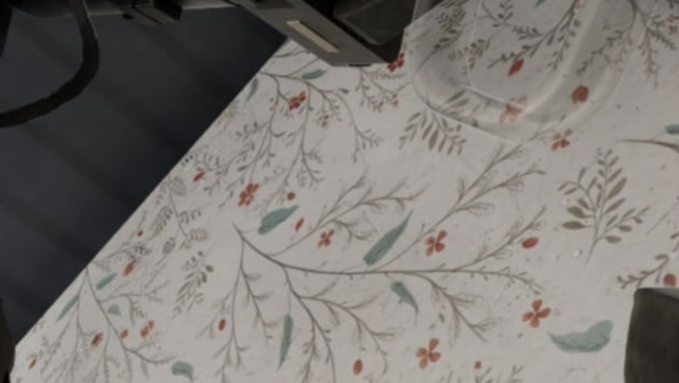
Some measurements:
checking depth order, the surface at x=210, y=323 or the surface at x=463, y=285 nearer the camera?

Looking at the surface at x=210, y=323 and the surface at x=463, y=285, what sits nearer the lens is the surface at x=463, y=285.

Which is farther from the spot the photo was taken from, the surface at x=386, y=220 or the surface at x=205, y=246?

For the surface at x=386, y=220 versus the surface at x=205, y=246, the deeper object is the surface at x=205, y=246.

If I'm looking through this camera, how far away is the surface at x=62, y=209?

The depth of the surface at x=62, y=209 is 778 mm.

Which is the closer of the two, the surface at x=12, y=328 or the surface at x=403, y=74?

Looking at the surface at x=12, y=328 and the surface at x=403, y=74, what sits nearer the lens is the surface at x=403, y=74.

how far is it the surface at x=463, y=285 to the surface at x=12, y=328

The Euclidean distance from the surface at x=463, y=285 to the surface at x=12, y=328 measures 482 mm.

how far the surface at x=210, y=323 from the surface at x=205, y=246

From the surface at x=210, y=323 to the surface at x=205, y=246 it is 74 mm.

